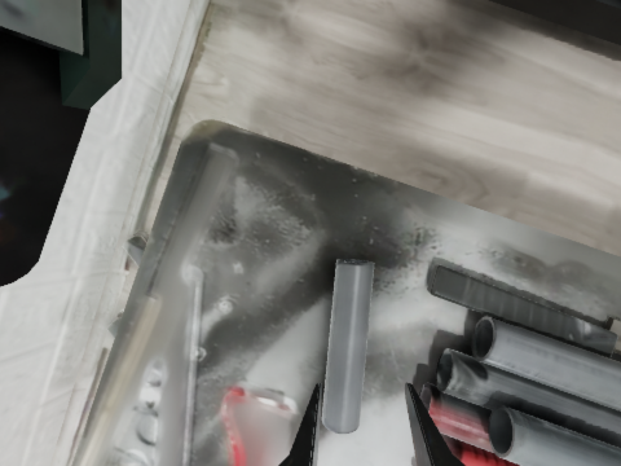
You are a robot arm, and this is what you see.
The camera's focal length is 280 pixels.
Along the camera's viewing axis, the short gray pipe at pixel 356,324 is 146 mm out.
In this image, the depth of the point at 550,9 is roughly 293 mm.
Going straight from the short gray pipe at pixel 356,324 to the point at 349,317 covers 5 mm.
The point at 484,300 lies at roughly 141 mm from the camera.
